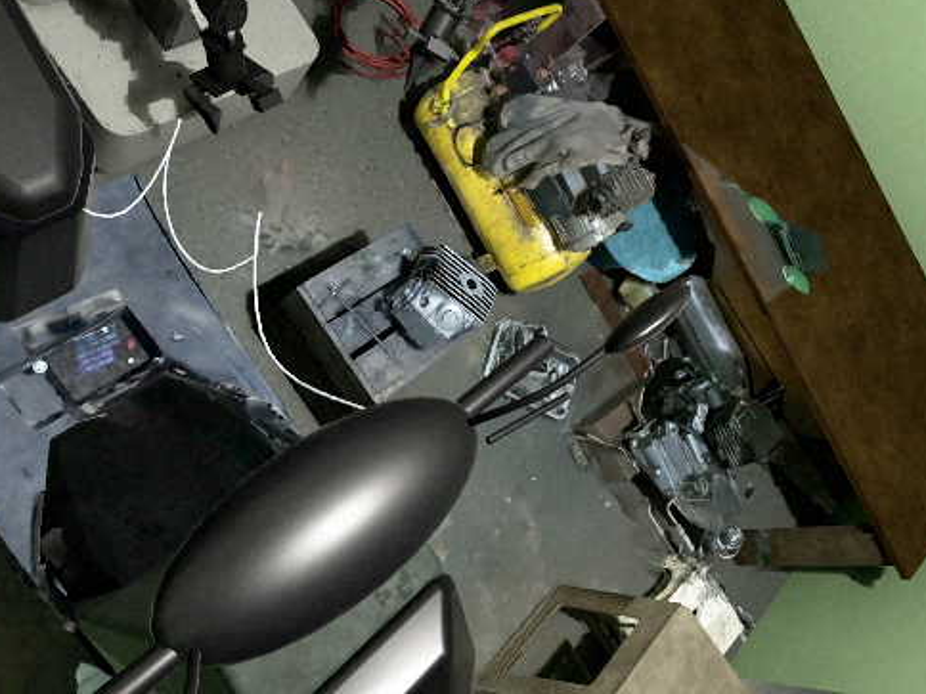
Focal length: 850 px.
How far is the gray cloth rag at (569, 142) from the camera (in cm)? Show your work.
Actual span: about 35.9 cm
Edges: (487, 142), (648, 142)
Span in the image = 648 - 487 = 161 px
Distance from the camera = focal length * actual span / span in the image = 850 * 35.9 / 161 = 189.5 cm
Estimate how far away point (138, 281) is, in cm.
145.1
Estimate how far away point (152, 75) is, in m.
1.637
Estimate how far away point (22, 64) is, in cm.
101.3
